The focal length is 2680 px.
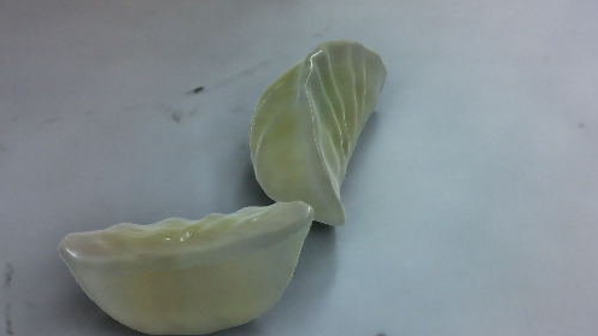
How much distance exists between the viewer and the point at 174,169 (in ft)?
2.195

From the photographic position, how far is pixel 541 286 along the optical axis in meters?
0.636

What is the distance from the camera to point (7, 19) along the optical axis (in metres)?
0.714

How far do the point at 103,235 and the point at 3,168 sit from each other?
5.3 cm

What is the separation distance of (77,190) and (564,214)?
12.0cm

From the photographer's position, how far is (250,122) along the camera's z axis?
0.682 meters

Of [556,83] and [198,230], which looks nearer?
[198,230]

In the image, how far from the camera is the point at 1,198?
26.08 inches

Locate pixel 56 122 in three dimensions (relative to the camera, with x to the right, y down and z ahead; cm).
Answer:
(-6.2, -1.2, 68.3)

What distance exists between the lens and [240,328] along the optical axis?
628 millimetres

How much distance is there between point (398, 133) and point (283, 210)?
0.066 meters

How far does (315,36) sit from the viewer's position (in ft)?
2.317

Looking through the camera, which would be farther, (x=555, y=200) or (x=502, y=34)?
(x=502, y=34)

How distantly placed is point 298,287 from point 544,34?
0.372ft

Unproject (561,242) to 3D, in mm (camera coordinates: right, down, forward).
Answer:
(63, 18, 647)

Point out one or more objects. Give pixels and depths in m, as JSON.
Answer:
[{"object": "yellow green dumpling", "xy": [334, 102], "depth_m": 0.656}]

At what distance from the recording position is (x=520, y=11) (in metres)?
0.712
